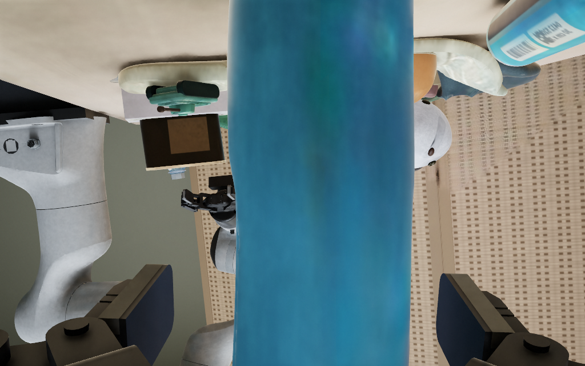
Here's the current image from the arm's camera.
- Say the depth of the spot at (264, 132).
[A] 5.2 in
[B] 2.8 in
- A
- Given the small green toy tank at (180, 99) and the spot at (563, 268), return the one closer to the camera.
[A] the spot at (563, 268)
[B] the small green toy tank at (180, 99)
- B
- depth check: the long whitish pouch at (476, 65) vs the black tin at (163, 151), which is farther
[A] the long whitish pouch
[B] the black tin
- B
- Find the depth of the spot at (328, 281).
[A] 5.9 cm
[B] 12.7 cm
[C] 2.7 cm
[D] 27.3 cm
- B
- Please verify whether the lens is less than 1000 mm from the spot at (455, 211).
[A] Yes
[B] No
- B
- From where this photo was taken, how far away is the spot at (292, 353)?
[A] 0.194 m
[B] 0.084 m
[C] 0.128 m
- C
